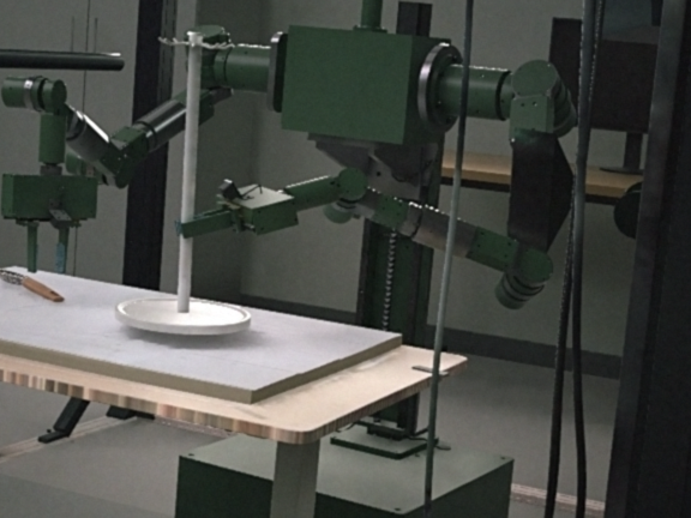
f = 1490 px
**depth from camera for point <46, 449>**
379 cm.

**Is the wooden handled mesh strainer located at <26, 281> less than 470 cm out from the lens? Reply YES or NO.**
YES.

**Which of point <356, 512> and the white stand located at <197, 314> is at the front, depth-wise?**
The white stand located at <197, 314>.

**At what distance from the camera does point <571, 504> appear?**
361 cm.

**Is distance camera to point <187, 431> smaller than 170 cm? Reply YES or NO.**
NO.

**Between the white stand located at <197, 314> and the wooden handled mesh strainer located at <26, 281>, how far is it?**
40 cm.

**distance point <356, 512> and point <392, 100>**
77 cm.

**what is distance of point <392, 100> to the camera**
276 cm.

